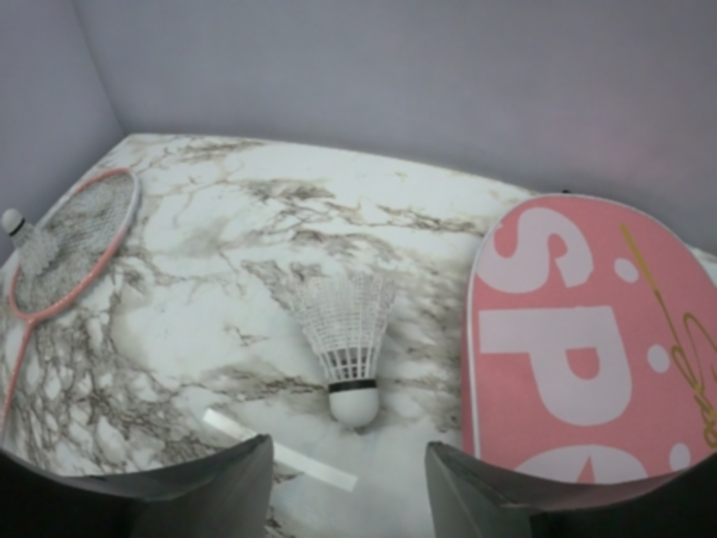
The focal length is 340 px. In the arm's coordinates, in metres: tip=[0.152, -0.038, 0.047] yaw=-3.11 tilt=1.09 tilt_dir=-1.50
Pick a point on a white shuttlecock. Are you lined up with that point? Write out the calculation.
White shuttlecock: at (9, 219)
Going straight down, the gripper lands at: (363, 462)
Error right in the image ~ -0.371 m
Error up in the image ~ 0.163 m
Image right, in the arm's axes = (cos(yaw), sin(yaw)) = (cos(-3.11), sin(-3.11)) = (-1.000, -0.032)
Image up, in the arm's axes = (-sin(yaw), cos(yaw)) = (0.032, -1.000)
Move = error right * image right + error up * image up = -0.371 * (-1.000, -0.032) + 0.163 * (0.032, -1.000) = (0.376, -0.151) m
New position = tip + move = (0.152, -0.038) + (0.376, -0.151) = (0.528, -0.189) m
Length of the move = sqrt(0.376**2 + (-0.151)**2) = 0.405 m
Lined up (within 0.02 m)? 0.405 >= 0.02, so no
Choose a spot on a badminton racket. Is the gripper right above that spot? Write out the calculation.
Badminton racket: at (111, 250)
Going straight down, the gripper lands at: (363, 462)
Error right in the image ~ -0.243 m
Error up in the image ~ 0.165 m
Image right, in the arm's axes = (cos(yaw), sin(yaw)) = (cos(-3.11), sin(-3.11)) = (-1.000, -0.032)
Image up, in the arm's axes = (-sin(yaw), cos(yaw)) = (0.032, -1.000)
Move = error right * image right + error up * image up = -0.243 * (-1.000, -0.032) + 0.165 * (0.032, -1.000) = (0.248, -0.157) m
New position = tip + move = (0.152, -0.038) + (0.248, -0.157) = (0.400, -0.195) m
Length of the move = sqrt(0.248**2 + (-0.157)**2) = 0.294 m
Lined up (within 0.02 m)? 0.294 >= 0.02, so no
